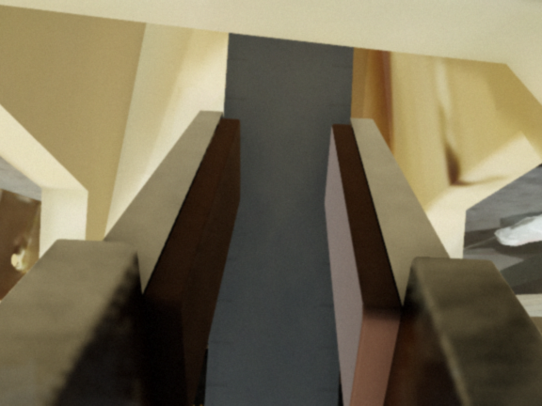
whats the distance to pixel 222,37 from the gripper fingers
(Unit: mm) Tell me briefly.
Right now, pixel 222,37 is 65 millimetres from the gripper tips.
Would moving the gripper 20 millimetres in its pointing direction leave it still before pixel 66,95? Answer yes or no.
no
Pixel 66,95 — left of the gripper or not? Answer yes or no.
yes
